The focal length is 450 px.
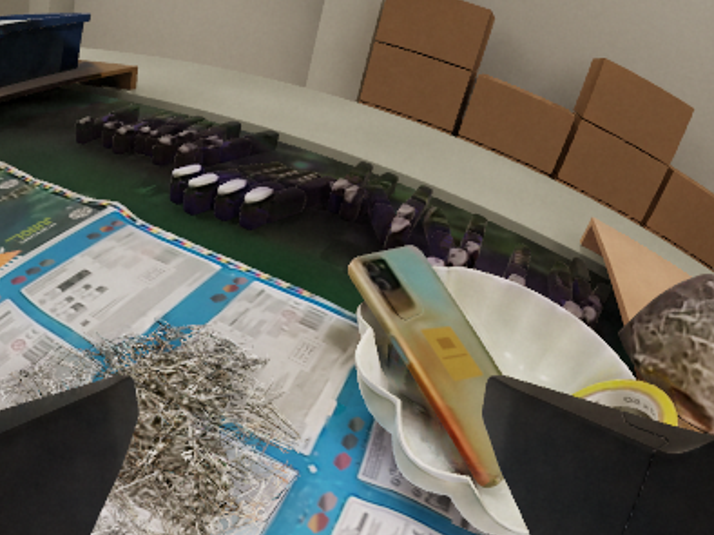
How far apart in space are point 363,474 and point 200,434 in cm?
9.4

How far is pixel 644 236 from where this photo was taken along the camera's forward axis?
0.911m

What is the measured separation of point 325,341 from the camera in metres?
0.328

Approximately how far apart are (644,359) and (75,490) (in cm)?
38.0

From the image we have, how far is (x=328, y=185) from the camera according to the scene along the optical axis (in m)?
0.555

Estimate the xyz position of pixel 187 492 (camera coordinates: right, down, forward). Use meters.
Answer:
(-0.083, 0.110, 0.194)

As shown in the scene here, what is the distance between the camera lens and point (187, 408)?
233 millimetres

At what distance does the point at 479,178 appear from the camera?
810 mm

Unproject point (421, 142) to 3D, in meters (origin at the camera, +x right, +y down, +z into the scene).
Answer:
(0.135, -0.260, 0.916)

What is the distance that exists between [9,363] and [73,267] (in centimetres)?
11.0

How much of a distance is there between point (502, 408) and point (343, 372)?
227 mm

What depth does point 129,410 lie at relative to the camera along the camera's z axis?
0.085m

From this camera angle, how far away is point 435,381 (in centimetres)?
25.1

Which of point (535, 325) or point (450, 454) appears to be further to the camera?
point (535, 325)

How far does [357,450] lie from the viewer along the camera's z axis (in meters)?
0.251

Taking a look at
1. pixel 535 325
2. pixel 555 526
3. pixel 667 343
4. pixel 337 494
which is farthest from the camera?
pixel 535 325

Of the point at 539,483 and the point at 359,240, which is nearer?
the point at 539,483
